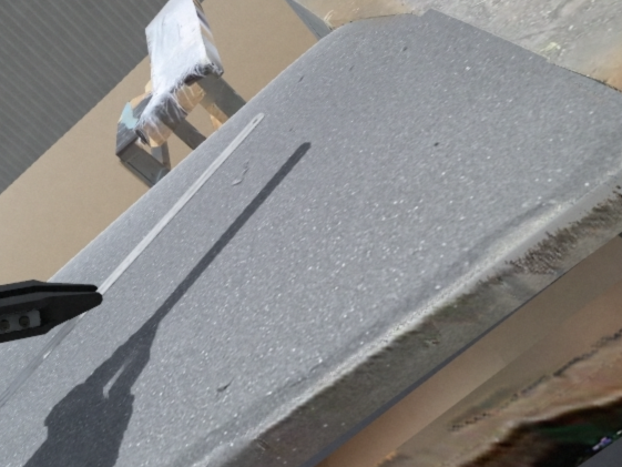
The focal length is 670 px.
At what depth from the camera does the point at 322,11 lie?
1.869 ft

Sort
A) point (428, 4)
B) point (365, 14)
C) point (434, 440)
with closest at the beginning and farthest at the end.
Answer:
point (434, 440) → point (428, 4) → point (365, 14)

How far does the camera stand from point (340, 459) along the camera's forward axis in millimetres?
336

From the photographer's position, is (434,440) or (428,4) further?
(428,4)

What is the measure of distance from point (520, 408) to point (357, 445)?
80mm

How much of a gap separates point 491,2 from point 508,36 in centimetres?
4.6

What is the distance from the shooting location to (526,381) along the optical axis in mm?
318

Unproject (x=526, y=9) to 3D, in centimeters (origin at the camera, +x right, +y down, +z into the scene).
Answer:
(11.3, -11.8, 35.3)

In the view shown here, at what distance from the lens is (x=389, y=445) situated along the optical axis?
32.3cm

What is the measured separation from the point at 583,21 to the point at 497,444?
0.204m

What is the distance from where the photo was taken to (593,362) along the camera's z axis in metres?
0.322

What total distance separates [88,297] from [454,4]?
28.0 cm

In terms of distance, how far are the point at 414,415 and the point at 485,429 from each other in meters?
0.034

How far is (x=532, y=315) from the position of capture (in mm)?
319

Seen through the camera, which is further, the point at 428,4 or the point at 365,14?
the point at 365,14

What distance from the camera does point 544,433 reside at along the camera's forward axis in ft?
1.107

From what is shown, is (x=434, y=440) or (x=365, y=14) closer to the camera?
(x=434, y=440)

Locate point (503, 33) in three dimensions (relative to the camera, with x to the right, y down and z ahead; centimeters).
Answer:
(10.1, -10.5, 35.1)

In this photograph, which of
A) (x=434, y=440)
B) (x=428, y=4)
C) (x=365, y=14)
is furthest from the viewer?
(x=365, y=14)

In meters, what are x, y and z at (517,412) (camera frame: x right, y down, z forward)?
(0.097, 0.084, 0.326)

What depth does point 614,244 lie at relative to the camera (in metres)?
0.315

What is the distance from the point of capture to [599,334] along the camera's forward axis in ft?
1.031

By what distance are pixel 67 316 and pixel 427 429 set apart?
201mm
